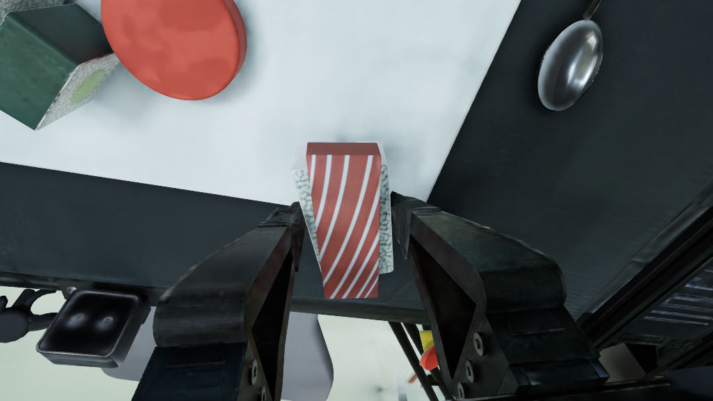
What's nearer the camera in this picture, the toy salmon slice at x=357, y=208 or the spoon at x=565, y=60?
Between the toy salmon slice at x=357, y=208 and the spoon at x=565, y=60, the one closer to the camera is the toy salmon slice.
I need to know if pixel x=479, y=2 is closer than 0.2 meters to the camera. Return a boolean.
true
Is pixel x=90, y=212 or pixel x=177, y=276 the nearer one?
Comparing pixel x=90, y=212 and pixel x=177, y=276, the smaller distance from the camera belongs to pixel x=90, y=212.
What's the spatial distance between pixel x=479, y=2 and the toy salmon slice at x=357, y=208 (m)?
The distance of pixel x=479, y=2 from the toy salmon slice at x=357, y=208 is about 0.108 meters.
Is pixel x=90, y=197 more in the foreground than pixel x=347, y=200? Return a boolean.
false
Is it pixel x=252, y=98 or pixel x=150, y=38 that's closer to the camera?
In this photo, of pixel x=252, y=98 and pixel x=150, y=38, the one closer to the camera is pixel x=150, y=38.
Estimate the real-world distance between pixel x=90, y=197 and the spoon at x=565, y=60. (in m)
As the crow flies, pixel x=90, y=197 to the spoon at x=565, y=60 is 0.276 meters.
